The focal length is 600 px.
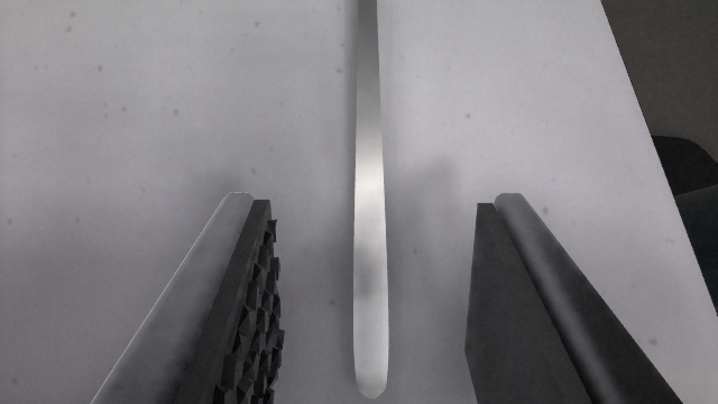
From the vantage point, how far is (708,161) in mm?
911

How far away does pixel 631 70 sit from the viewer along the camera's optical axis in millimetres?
970

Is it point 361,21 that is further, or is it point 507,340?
point 361,21

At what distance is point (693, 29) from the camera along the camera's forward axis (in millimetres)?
979

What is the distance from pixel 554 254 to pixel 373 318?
0.167 feet

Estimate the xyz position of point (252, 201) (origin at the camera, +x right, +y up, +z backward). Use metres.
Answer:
(-0.014, 0.000, -0.079)

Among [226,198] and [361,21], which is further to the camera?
[361,21]

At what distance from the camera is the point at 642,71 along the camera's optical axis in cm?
96.9

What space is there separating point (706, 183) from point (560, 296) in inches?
39.03

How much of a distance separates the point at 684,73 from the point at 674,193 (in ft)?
0.696

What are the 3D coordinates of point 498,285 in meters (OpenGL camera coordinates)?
(0.016, -0.009, -0.067)

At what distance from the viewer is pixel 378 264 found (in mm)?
109

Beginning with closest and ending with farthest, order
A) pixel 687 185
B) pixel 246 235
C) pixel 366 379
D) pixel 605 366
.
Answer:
1. pixel 605 366
2. pixel 246 235
3. pixel 366 379
4. pixel 687 185

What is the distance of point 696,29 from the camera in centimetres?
97.9

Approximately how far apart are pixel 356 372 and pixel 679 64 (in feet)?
3.413

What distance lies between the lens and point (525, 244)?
66 millimetres

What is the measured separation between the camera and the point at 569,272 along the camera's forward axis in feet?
0.197
